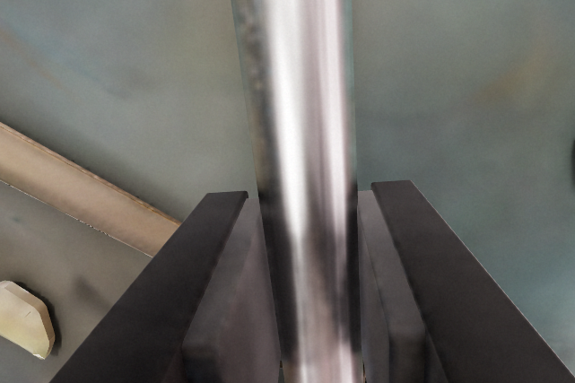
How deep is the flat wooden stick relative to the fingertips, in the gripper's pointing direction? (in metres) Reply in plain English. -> Looking down the gripper's axis, the fingertips are behind the flat wooden stick by 0.04 metres.
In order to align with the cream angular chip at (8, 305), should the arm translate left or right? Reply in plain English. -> Relative to the gripper, the cream angular chip at (8, 305) is on the left.
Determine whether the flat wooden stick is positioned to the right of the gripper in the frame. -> no
